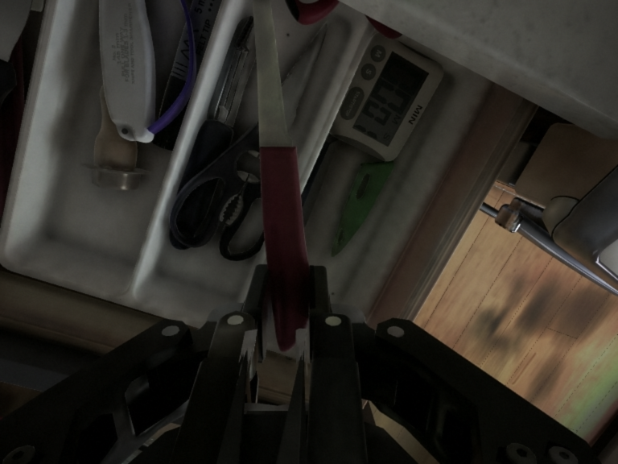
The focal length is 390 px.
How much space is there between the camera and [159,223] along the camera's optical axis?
11.82 inches

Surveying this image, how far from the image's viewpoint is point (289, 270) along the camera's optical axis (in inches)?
6.08

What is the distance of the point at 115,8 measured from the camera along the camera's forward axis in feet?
0.823

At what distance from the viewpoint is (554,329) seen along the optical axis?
135.0cm

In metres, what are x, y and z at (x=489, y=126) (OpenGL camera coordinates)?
(0.124, 0.072, -0.265)

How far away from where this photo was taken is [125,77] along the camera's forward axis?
10.09 inches

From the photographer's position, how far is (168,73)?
298mm

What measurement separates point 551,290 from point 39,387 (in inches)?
56.45

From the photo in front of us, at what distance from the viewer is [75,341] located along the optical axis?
10.72 inches

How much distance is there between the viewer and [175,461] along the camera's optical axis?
0.072 m

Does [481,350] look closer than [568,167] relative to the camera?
No

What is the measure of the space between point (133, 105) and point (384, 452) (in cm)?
25.7

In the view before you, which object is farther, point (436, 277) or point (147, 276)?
point (147, 276)

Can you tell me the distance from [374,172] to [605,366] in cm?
160.5

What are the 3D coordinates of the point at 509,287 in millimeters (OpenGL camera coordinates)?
(661, -184, -1275)

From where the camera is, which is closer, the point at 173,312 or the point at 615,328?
the point at 173,312

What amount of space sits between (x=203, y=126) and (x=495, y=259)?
1.166 metres
